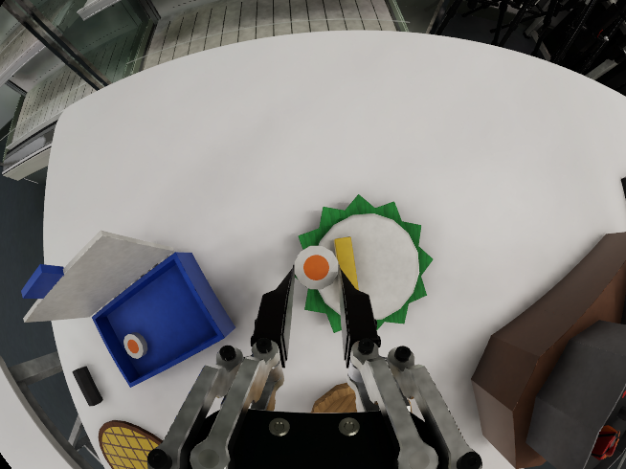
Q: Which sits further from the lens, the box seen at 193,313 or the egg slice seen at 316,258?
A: It would be the box.
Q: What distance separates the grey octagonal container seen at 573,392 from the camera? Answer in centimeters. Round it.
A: Roughly 10cm.
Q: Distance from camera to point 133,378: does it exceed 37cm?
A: No.
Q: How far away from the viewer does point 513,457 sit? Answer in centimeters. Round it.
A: It's 13cm away.
